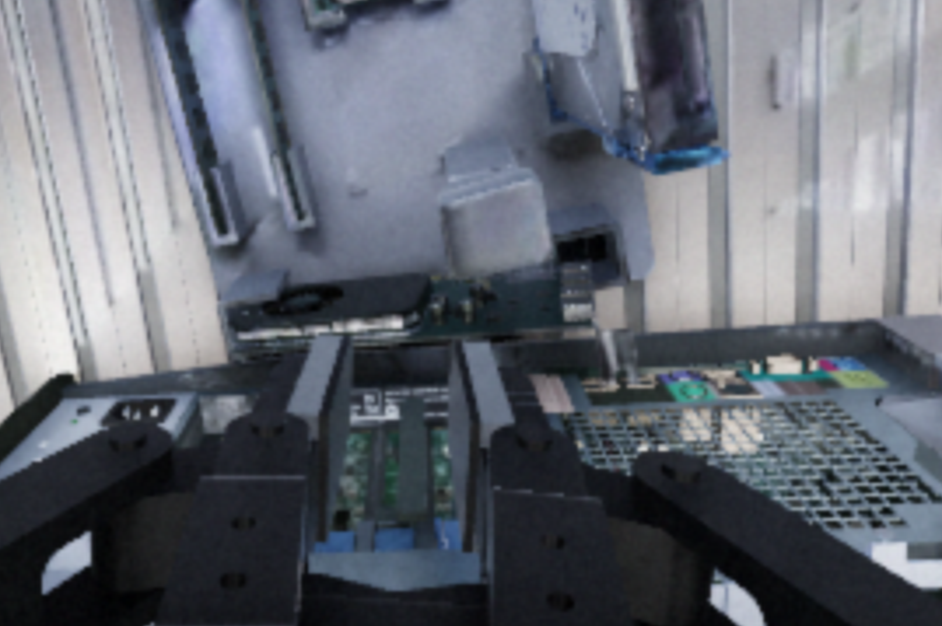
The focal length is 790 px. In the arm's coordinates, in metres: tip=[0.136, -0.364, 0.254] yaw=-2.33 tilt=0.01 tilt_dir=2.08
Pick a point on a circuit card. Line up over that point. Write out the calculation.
Circuit card: at (379, 313)
Going straight down, the gripper lands at: (408, 183)
Error right in the image ≈ -0.009 m
Error up in the image ≈ -0.038 m
Image right, in the arm's axes = (cos(yaw), sin(yaw)) = (cos(-2.33), sin(-2.33)) = (-0.688, -0.725)
Image up, in the arm's axes = (-sin(yaw), cos(yaw)) = (0.725, -0.688)
Move = error right × image right + error up × image up = -0.009 × (-0.688, -0.725) + (-0.038) × (0.725, -0.688) = (-0.021, 0.033) m
Goal = tip + move = (0.136, -0.364) + (-0.021, 0.033) = (0.115, -0.331) m
Distance to move = √((-0.021)² + 0.033²) = 0.039 m
Lined up already (within 0.02 m)? 0.039 ≥ 0.02, so no
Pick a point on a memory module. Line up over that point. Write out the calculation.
Memory module: at (281, 155)
Going straight down, the gripper lands at: (408, 183)
Error right in the image ≈ -0.055 m
Error up in the image ≈ 0.016 m
Image right, in the arm's axes = (cos(yaw), sin(yaw)) = (cos(-2.33), sin(-2.33)) = (-0.688, -0.725)
Image up, in the arm's axes = (-sin(yaw), cos(yaw)) = (0.725, -0.688)
Move = error right × image right + error up × image up = -0.055 × (-0.688, -0.725) + 0.016 × (0.725, -0.688) = (0.049, 0.029) m
Goal = tip + move = (0.136, -0.364) + (0.049, 0.029) = (0.185, -0.335) m
Distance to move = √(0.049² + 0.029²) = 0.057 m
Lined up already (within 0.02 m)? 0.057 ≥ 0.02, so no
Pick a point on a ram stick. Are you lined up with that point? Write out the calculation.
Ram stick: at (166, 5)
Going straight down, the gripper lands at: (408, 183)
Error right in the image ≈ -0.107 m
Error up in the image ≈ 0.078 m
Image right, in the arm's axes = (cos(yaw), sin(yaw)) = (cos(-2.33), sin(-2.33)) = (-0.688, -0.725)
Image up, in the arm's axes = (-sin(yaw), cos(yaw)) = (0.725, -0.688)
Move = error right × image right + error up × image up = -0.107 × (-0.688, -0.725) + 0.078 × (0.725, -0.688) = (0.130, 0.024) m
Goal = tip + move = (0.136, -0.364) + (0.130, 0.024) = (0.266, -0.340) m
Distance to move = √(0.130² + 0.024²) = 0.132 m
Lined up (within 0.02 m)? 0.132 ≥ 0.02, so no
